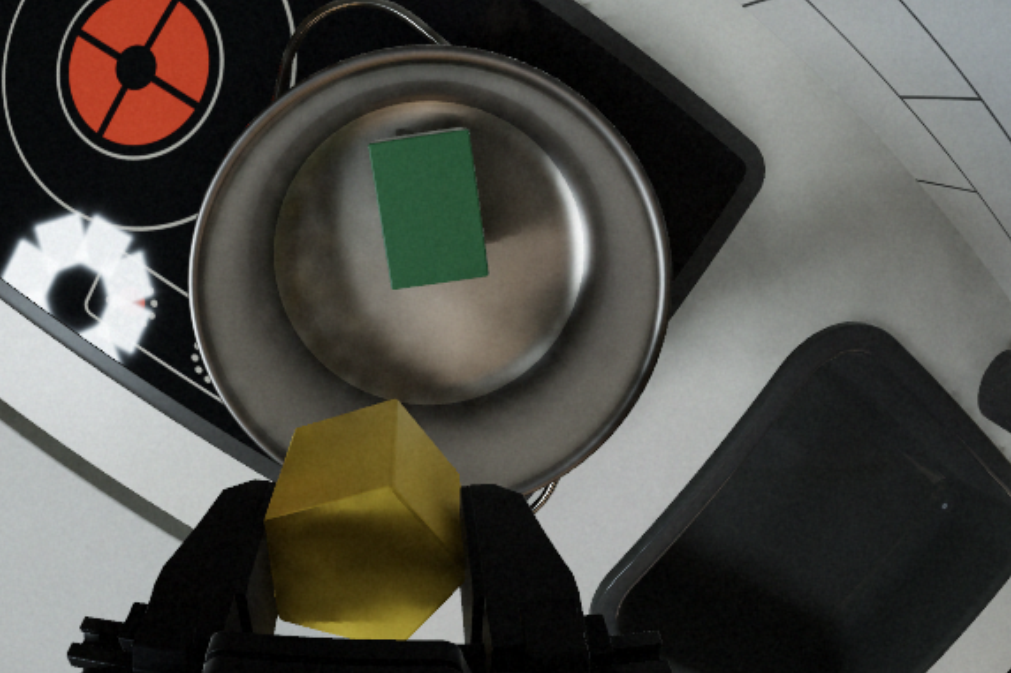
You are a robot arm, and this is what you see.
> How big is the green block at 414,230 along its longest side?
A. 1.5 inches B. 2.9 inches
A. 1.5 inches
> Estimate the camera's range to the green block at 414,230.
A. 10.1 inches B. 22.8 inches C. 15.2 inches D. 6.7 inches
D. 6.7 inches
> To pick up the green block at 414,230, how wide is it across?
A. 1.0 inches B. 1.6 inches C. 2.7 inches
A. 1.0 inches
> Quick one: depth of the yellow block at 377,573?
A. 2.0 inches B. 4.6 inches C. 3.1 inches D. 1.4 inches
B. 4.6 inches
